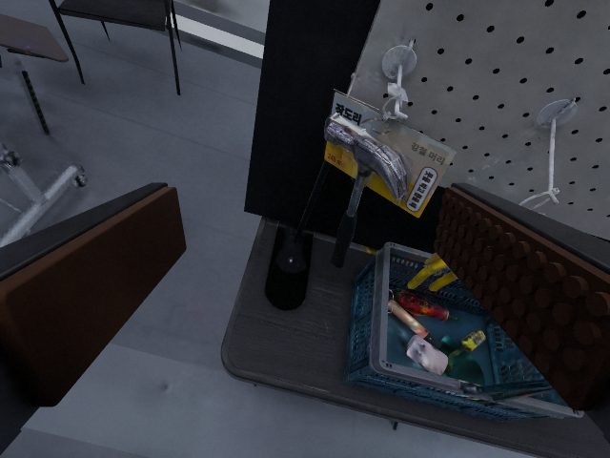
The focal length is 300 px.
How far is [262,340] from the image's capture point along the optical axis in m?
0.518

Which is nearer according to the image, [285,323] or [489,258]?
[489,258]

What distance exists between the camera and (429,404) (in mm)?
515

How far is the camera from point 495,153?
14.27 inches

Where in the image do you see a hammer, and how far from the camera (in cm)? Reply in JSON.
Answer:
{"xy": [355, 141], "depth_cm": 30.8}

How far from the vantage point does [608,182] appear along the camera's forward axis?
0.364 meters

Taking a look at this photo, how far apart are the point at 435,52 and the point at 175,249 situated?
1.029 feet

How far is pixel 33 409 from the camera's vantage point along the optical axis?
44mm

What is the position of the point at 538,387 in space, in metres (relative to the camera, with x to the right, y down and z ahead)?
(0.251, 0.170, 0.322)

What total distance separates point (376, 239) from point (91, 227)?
0.615 meters

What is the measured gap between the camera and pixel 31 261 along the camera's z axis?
44 mm

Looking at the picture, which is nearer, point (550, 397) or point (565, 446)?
point (550, 397)

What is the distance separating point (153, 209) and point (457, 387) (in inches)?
18.20

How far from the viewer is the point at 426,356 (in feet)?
1.701

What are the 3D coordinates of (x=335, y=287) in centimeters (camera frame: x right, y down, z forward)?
(6.2, 11.7, 60.1)

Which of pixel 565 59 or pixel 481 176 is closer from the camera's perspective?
pixel 565 59

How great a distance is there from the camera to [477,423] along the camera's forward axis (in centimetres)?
52.0

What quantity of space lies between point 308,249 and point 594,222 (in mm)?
452
